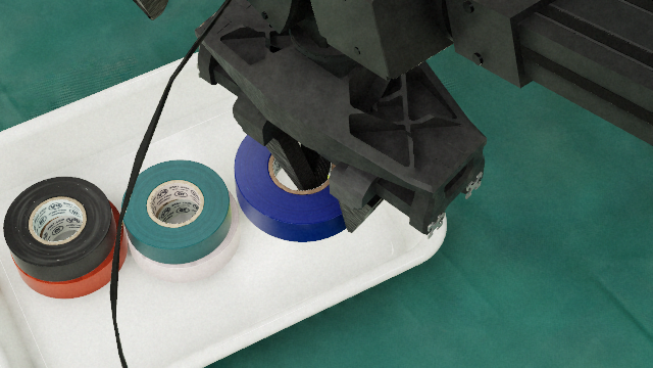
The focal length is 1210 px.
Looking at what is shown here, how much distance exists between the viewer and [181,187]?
796mm

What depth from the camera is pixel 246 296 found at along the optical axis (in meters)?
0.786

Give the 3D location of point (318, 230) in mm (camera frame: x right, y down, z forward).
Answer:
(-4, 25, 645)

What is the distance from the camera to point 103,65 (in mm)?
907

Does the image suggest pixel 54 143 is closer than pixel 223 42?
No

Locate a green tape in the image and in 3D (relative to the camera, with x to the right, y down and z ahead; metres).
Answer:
(176, 175), at (-0.099, -0.006, 0.795)

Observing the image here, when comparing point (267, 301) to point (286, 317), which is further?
point (267, 301)

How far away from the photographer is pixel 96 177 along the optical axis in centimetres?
84.4

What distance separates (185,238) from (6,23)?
28.0cm

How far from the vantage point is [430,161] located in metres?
0.545

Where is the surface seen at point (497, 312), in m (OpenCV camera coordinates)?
(0.110, 0.083, 0.779)

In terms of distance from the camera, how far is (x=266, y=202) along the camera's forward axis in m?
0.645

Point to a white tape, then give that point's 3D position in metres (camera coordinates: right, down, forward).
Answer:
[187,269], at (-0.090, 0.055, 0.779)

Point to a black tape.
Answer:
(27, 246)

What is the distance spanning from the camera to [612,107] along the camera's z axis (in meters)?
0.349

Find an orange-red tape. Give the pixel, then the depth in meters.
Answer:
[92,281], 0.780 meters

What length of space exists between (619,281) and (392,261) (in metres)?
0.156

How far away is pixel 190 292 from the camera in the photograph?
789 mm

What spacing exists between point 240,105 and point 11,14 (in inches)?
16.09

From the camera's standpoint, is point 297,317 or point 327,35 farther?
point 297,317

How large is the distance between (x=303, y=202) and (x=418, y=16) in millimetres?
255
